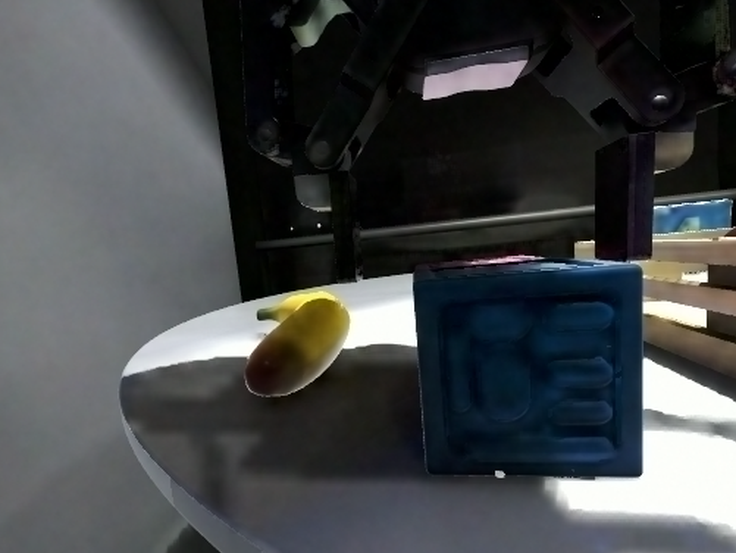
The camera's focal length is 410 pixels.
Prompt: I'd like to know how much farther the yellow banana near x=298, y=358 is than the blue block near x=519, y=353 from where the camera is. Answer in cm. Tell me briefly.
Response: Roughly 6.7 centimetres.

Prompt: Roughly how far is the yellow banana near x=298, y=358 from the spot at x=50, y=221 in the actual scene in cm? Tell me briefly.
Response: ~61.1 centimetres

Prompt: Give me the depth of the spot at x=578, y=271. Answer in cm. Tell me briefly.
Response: Looks like 10.2 centimetres.

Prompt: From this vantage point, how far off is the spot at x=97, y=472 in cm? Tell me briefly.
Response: About 59.9 centimetres from the camera.

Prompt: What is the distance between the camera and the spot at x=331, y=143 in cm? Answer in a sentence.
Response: Its depth is about 13.1 centimetres.

